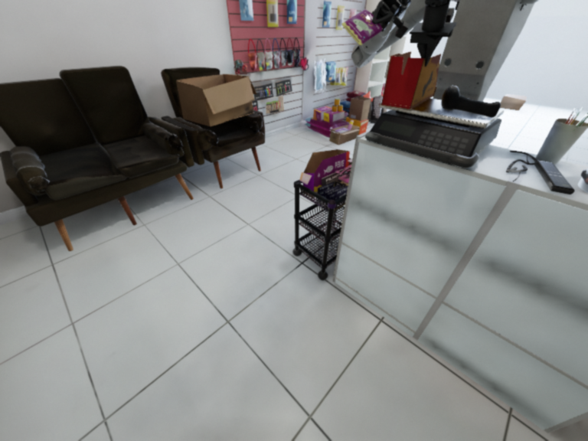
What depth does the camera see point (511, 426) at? 952 millimeters
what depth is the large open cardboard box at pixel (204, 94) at 1844 millimeters
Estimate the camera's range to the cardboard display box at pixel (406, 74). 781 millimeters
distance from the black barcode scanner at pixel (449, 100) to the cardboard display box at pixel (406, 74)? 162 millimeters
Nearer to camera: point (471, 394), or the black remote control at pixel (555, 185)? the black remote control at pixel (555, 185)
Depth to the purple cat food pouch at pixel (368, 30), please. 848 millimeters
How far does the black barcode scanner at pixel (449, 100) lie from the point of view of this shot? 785 millimeters
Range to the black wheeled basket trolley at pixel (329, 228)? 1244 millimeters
